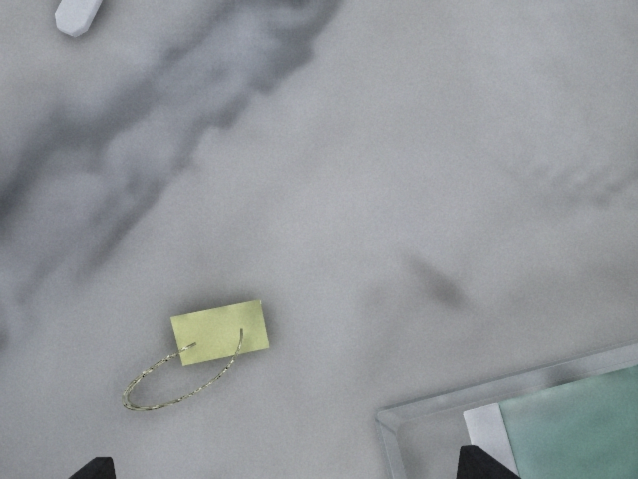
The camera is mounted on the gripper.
To bring the tool in line with point <386, 234>, nudge it right.
The horizontal offset in the image from the tool tip to point <547, 440> is 3.2 in right.
To be level with point <386, 234>, the gripper must still advance 5.4 in.
Along the tool axis, point <312, 469> sits beyond the tool tip by 3.4 in.
The off-center distance of point <312, 469> from the gripper centerline is 0.3 in right.
The forward offset of point <547, 440> from the gripper's fingertips along the gripper's pointing direction is 2.1 in.
